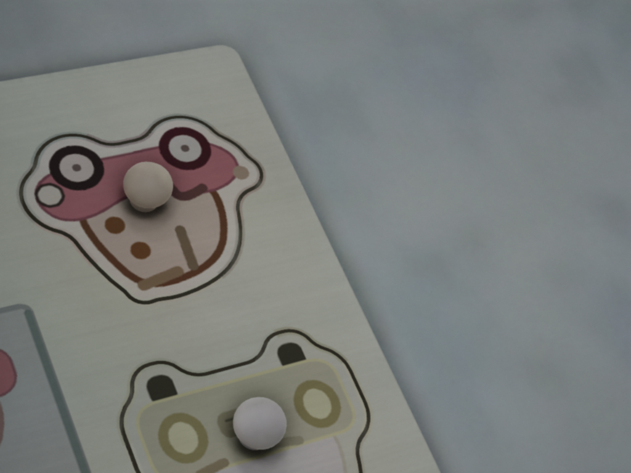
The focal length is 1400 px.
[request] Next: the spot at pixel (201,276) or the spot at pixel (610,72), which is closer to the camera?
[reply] the spot at pixel (201,276)
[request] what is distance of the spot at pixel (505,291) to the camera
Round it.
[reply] 35 cm
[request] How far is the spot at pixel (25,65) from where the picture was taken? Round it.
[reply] 35 cm
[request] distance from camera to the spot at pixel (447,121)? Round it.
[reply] 38 cm
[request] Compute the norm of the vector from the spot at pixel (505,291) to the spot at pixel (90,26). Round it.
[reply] 13 cm
